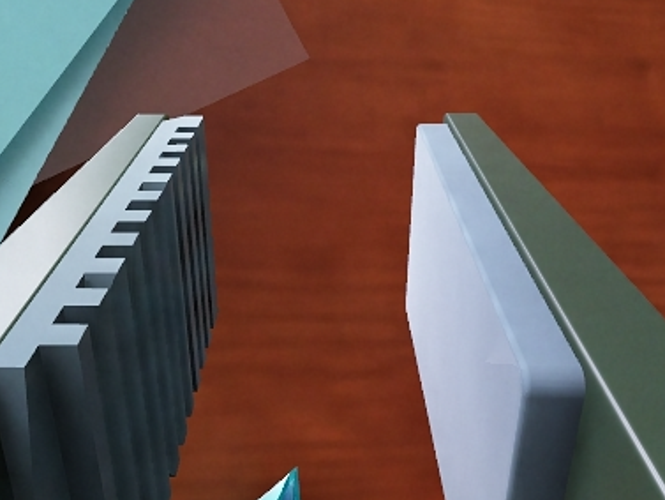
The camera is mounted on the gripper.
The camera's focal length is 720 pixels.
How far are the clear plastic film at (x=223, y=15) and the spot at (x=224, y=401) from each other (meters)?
0.09

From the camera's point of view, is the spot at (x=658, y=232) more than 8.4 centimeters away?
yes

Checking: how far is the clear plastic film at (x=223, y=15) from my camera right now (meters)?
0.17

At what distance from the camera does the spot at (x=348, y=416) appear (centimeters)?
16

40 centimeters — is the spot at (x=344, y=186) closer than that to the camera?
yes

